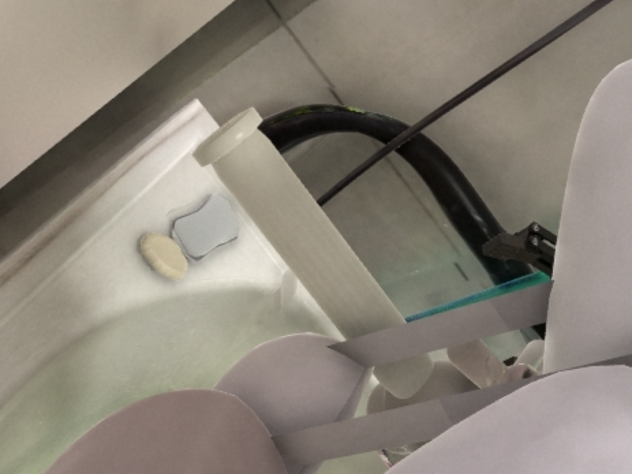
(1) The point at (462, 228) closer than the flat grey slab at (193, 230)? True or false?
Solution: false
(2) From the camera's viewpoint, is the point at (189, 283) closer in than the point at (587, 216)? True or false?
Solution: false
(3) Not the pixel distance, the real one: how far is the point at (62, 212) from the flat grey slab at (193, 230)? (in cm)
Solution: 11.4
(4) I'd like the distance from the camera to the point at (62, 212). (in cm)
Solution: 58.1
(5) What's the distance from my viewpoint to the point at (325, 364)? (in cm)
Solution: 32.5
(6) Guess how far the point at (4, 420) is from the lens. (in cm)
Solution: 56.6
